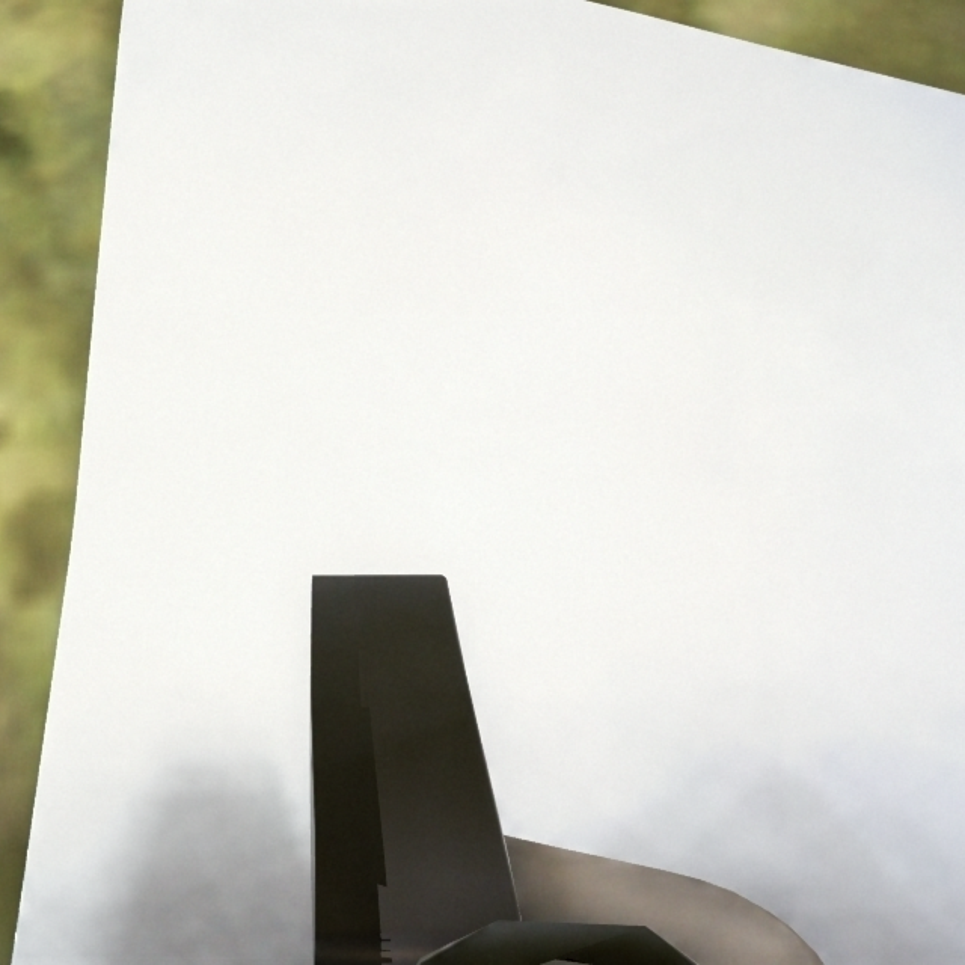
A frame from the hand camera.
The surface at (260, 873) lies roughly 3 centimeters from the fingertips.
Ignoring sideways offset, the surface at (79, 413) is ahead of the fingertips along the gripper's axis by 5 centimeters.
